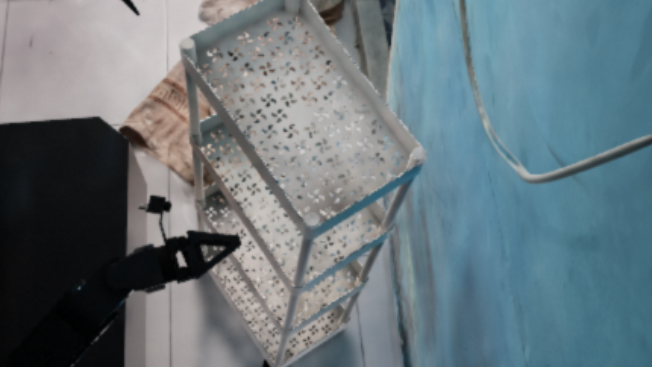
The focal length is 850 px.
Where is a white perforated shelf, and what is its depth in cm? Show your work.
Pixel: (385, 119)
Opposite edges: (241, 148), (357, 66)
Span in the image = √((357 − 241)² + (148 − 66)²) = 142 px
True span ≈ 19.5 cm
Distance = focal length × true span / span in the image = 850 × 19.5 / 142 = 116.7 cm
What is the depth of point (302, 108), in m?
1.158
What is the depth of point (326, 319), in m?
1.824
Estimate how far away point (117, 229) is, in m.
1.655
